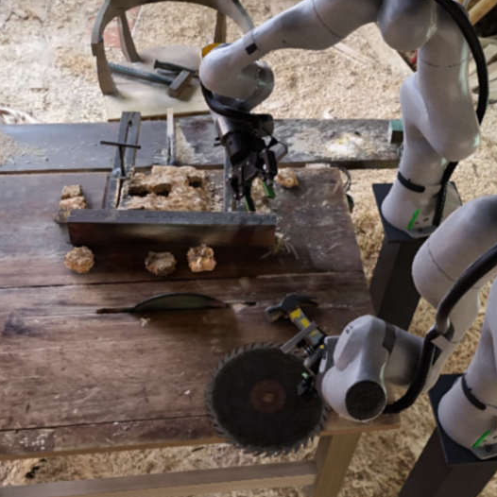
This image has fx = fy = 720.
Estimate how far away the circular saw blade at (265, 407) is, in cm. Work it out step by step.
True size ≈ 26.4 cm
Opposite edges: (238, 349), (288, 454)
Apparent size = √((288 - 238)² + (454 - 349)²) = 116 px
Distance from the camera = focal length × true size / apparent size = 720 × 26.4 / 116 = 163.9 cm
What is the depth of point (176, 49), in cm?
286.9
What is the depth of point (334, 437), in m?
1.676
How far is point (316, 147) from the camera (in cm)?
225.8
